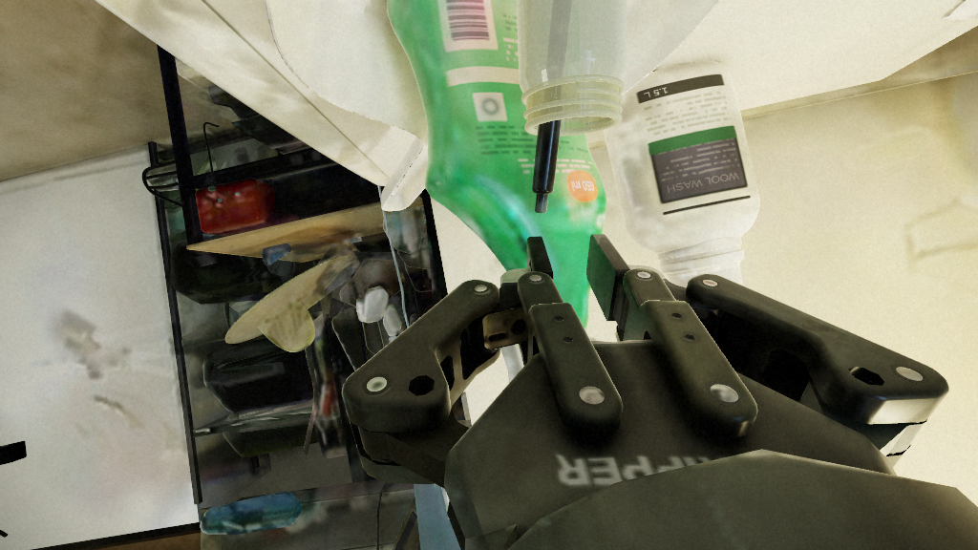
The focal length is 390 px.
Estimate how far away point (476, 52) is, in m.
0.197
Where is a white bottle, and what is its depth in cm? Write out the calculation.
Pixel: (658, 171)
Edge pixels: (660, 69), (699, 243)
Size in the image = √((699 - 660)² + (243 - 69)²) = 178 px
Physical size ≈ 16.4 cm
Distance = focal length × physical size / size in the image = 390 × 16.4 / 178 = 35.9 cm
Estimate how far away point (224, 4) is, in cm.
19.8
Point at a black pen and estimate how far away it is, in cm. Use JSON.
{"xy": [546, 187], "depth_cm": 18.4}
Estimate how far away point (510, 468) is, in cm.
7.0
